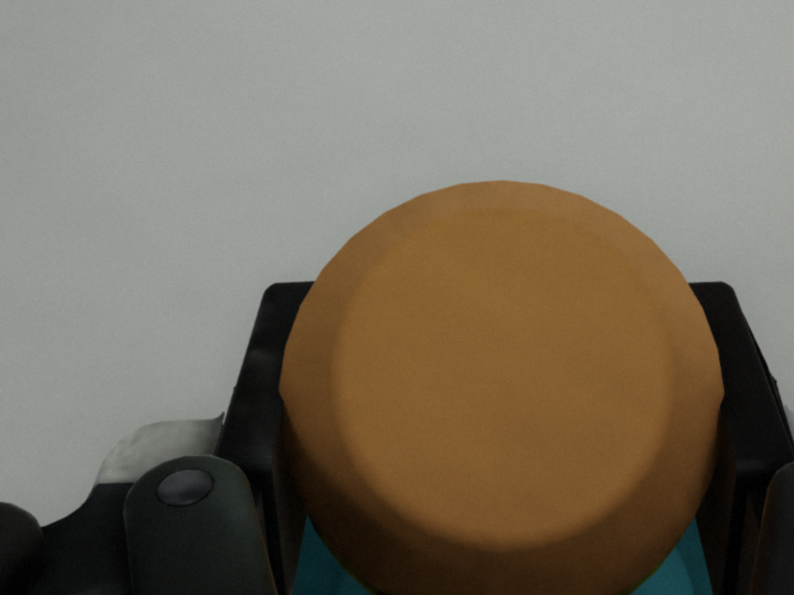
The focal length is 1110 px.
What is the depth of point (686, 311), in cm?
12.1
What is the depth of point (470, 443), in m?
0.108
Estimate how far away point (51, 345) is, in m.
0.216
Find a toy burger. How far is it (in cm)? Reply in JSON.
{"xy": [481, 407], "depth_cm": 10.9}
